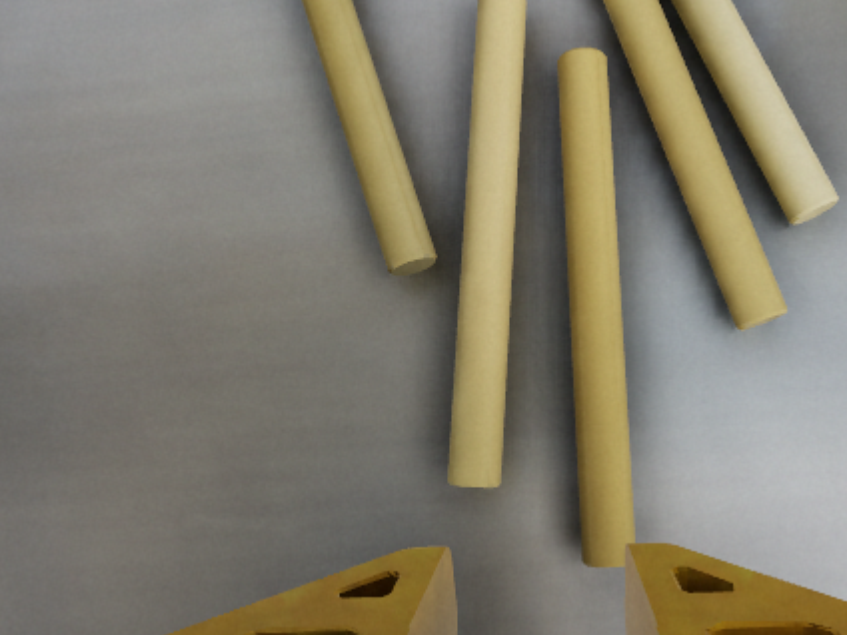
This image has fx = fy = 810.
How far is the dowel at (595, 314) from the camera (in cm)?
14.0
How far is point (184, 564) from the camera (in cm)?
14.7
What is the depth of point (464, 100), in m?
0.155
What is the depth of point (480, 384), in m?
0.137
